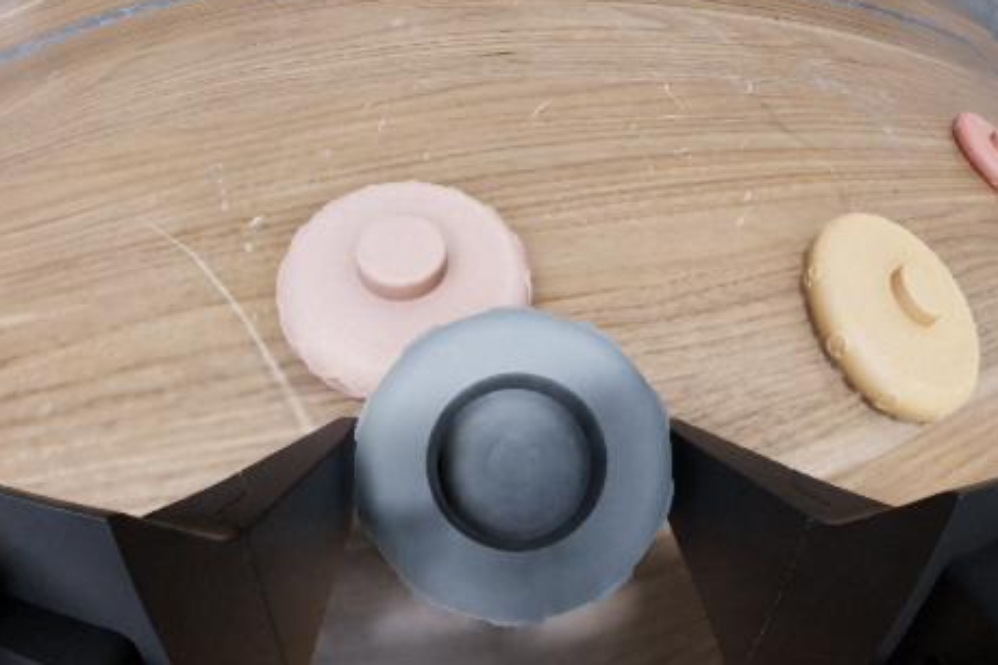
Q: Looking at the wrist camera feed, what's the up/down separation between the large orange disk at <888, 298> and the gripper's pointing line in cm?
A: According to the wrist camera, the large orange disk at <888, 298> sits relative to the claw's center line at 1.7 cm up.
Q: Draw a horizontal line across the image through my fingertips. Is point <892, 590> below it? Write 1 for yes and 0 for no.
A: 1.
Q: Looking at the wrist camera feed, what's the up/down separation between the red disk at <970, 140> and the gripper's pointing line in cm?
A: According to the wrist camera, the red disk at <970, 140> sits relative to the claw's center line at 10.2 cm up.
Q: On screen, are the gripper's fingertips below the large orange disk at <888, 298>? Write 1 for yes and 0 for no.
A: 1.
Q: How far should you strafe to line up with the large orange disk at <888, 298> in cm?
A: Laterally, the large orange disk at <888, 298> lies away from the gripper tips by 14.9 cm to the right.
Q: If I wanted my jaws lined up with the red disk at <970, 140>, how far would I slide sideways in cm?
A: Measured left/right from the fingertips, the red disk at <970, 140> sits 34.0 cm to the right.
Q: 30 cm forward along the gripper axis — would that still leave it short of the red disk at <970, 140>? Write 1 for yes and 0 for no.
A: 0
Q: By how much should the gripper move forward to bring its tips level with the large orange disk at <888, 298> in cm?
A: The axial distance from the jaws to the large orange disk at <888, 298> is 5.7 cm.
